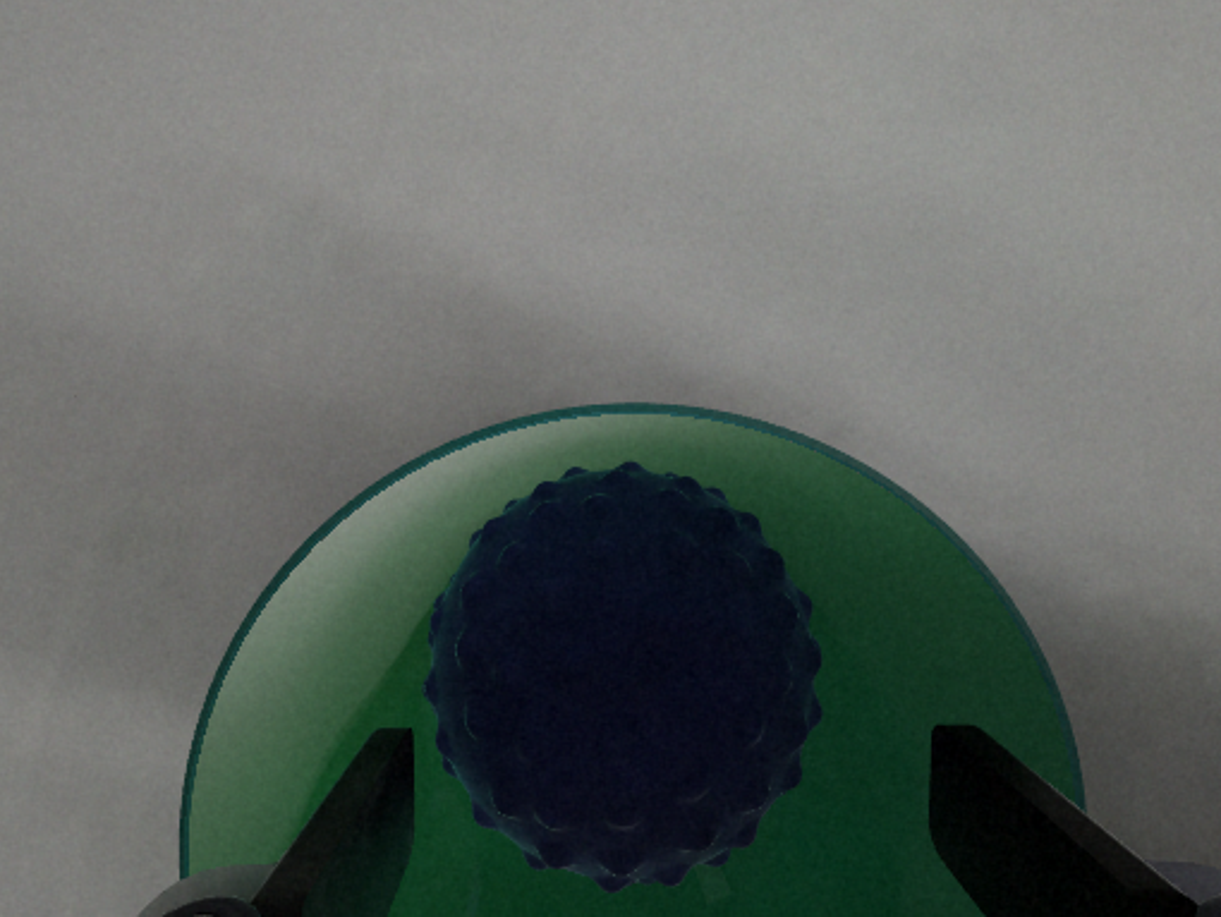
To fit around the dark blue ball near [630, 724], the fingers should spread 7.2 cm.
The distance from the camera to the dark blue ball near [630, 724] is 9.6 cm.
